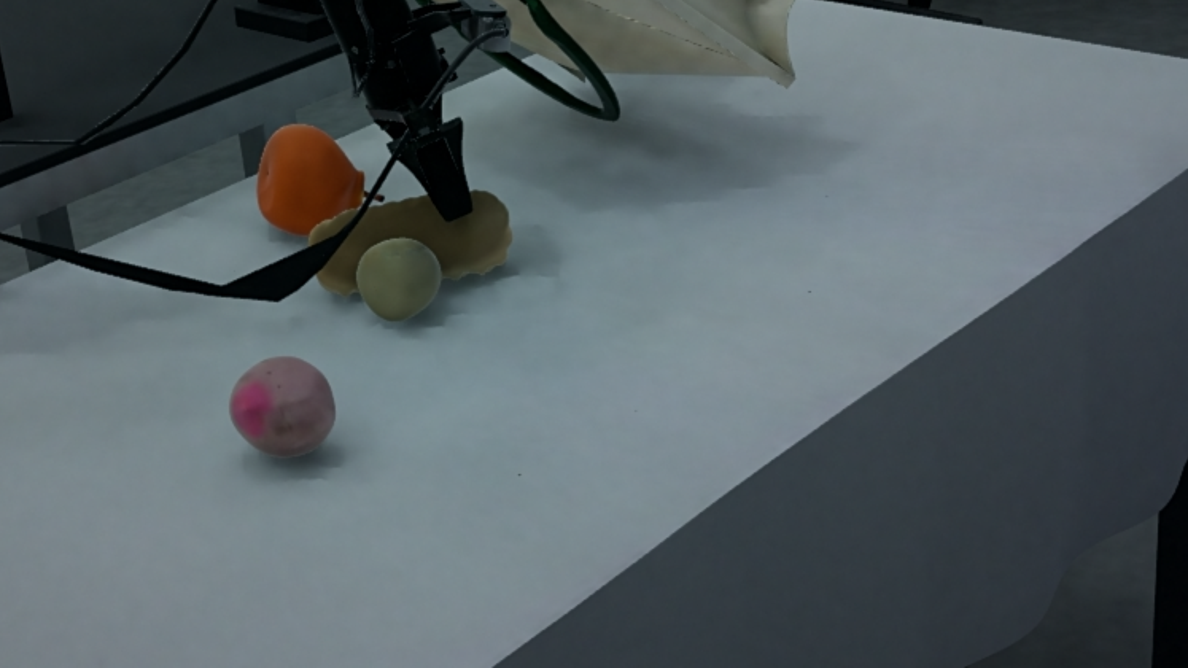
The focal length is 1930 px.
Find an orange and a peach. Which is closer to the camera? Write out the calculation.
Orange: at (315, 194), depth: about 150.1 cm
Peach: at (288, 412), depth: about 117.7 cm
Comparison: 117.7 < 150.1
Answer: peach
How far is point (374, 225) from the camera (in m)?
1.414
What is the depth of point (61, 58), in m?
1.782
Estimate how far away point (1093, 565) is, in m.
2.288
